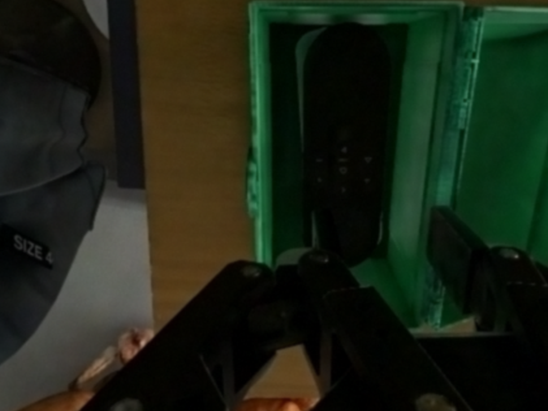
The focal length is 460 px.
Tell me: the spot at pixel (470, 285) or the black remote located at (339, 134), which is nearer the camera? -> spot at pixel (470, 285)
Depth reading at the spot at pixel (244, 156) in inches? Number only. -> 9.5
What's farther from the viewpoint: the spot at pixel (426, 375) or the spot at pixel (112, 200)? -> spot at pixel (112, 200)
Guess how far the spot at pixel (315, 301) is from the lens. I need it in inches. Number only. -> 4.2
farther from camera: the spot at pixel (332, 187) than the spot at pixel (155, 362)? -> Yes.
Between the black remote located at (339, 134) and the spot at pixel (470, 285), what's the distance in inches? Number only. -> 3.8
